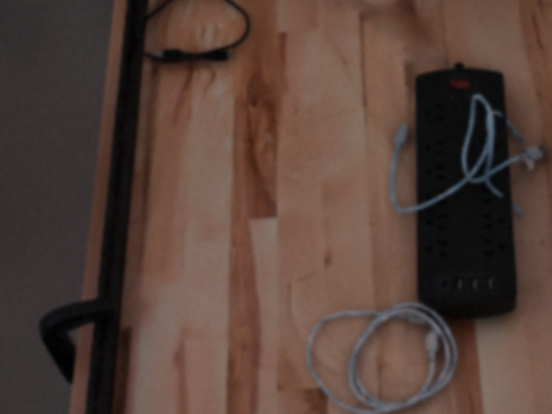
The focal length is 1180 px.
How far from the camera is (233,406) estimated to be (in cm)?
107.4

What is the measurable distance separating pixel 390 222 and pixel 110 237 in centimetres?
27.7

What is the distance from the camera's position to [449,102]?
3.952ft

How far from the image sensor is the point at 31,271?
2.227 metres

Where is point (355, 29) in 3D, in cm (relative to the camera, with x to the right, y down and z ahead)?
(8.9, -19.8, 132.1)

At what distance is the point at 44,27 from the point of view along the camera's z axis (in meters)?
2.588

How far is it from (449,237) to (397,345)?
11.5 centimetres

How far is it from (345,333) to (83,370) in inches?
9.69

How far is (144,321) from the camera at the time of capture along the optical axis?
1138 millimetres

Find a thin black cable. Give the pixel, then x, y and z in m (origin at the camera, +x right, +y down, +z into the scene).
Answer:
(164, 54), at (-0.122, -0.168, 1.324)

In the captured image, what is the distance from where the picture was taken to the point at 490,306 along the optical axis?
1.070 metres

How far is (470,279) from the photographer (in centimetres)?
108.1

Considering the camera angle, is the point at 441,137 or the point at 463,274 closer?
the point at 463,274

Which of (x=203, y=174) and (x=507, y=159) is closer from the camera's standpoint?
(x=507, y=159)

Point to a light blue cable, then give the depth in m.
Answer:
(532, 154), 1.167 m

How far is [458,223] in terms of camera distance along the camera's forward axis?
1.118 metres

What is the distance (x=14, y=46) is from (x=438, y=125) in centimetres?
157.4

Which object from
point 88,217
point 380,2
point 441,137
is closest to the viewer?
point 441,137

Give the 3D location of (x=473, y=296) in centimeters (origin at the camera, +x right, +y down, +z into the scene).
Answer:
(18.1, 8.2, 107.0)

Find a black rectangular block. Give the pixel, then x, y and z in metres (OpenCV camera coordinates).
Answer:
(460, 247), at (0.173, 0.038, 1.102)
